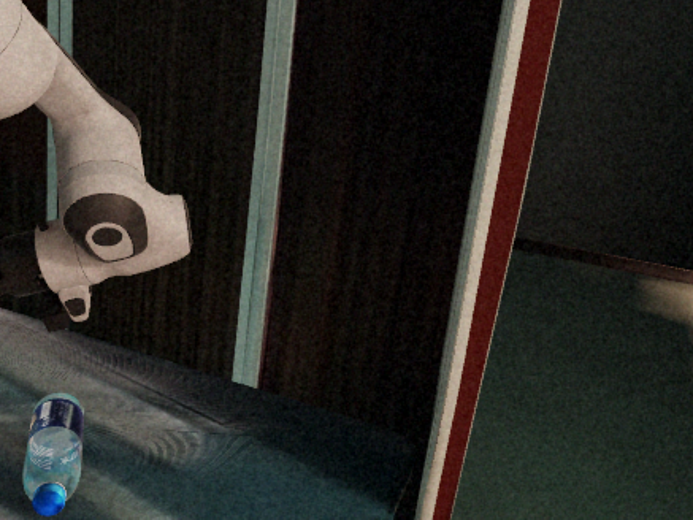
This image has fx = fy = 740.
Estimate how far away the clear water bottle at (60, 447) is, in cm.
90.1
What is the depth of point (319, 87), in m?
1.30
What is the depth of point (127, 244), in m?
0.82
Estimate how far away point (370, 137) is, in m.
1.33
